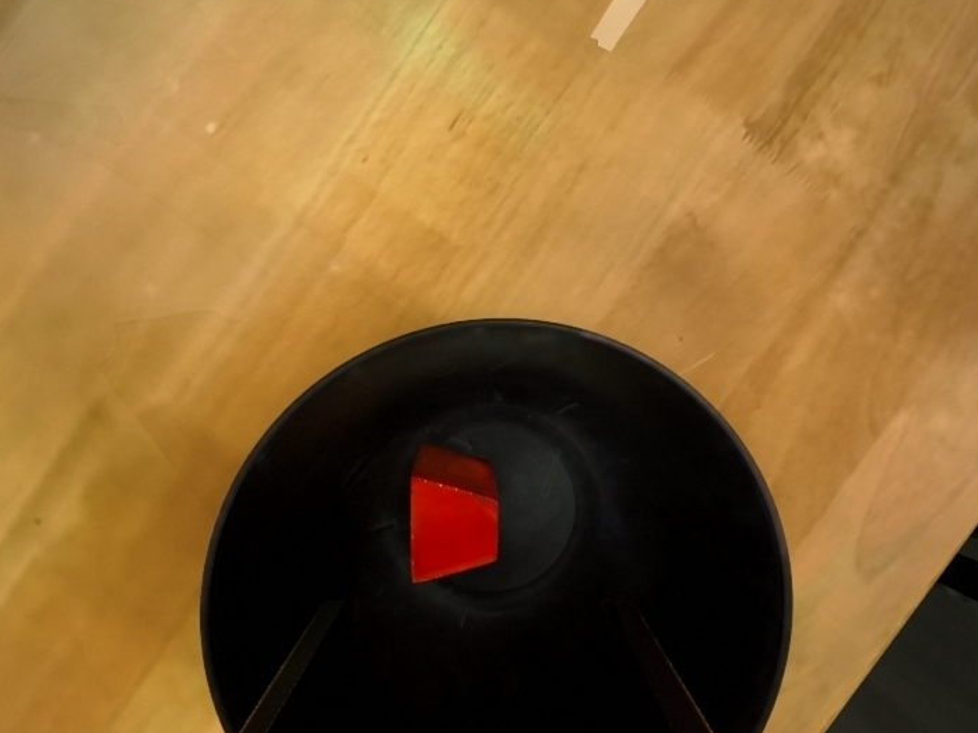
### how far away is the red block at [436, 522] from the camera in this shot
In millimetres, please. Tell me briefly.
The red block at [436, 522] sits 113 mm from the camera.

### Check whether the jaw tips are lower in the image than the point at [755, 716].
Nope.

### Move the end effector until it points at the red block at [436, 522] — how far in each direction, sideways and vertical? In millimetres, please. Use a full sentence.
For the TCP to aim directly at the red block at [436, 522], the required in-plane correction is 16 mm left and 6 mm up.

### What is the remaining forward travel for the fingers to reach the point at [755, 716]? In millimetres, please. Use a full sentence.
The fingertips would come level with the point at [755, 716] after a forward move of 18 mm.

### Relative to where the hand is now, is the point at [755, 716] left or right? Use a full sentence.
The side of the gripper that the point at [755, 716] is on is the right.

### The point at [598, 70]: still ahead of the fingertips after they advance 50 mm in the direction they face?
Yep.

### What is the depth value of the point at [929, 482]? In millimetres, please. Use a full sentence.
The estimated depth of the point at [929, 482] from the camera is 163 mm.

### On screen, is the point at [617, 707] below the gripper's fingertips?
Yep.

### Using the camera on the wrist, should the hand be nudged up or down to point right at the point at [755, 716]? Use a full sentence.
In the camera picture, the jaws need to travel toward the point at [755, 716] by going down.

